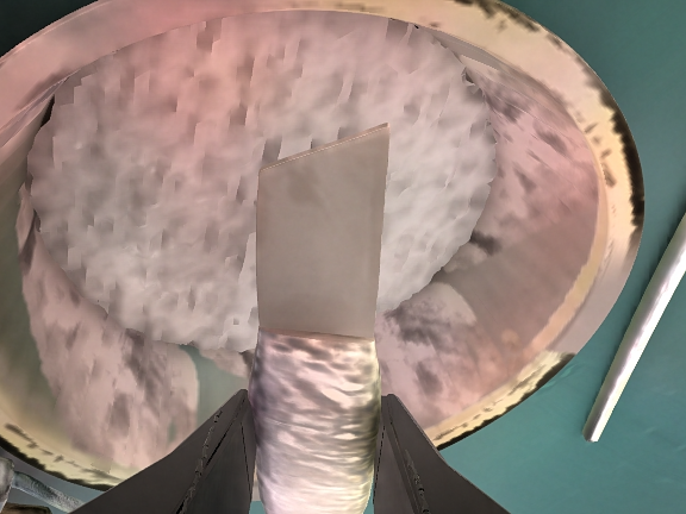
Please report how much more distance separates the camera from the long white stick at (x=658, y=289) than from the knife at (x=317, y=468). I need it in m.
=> I'd say 0.089 m.
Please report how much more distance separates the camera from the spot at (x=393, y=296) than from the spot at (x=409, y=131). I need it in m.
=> I'd say 0.038 m.
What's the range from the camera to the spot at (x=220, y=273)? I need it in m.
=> Maybe 0.189 m.
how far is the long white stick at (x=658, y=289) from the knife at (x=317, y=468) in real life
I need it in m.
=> Around 0.133 m, point to point.
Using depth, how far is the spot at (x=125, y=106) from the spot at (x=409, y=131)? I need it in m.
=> Just about 0.056 m.
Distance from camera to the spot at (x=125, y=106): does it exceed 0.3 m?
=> no
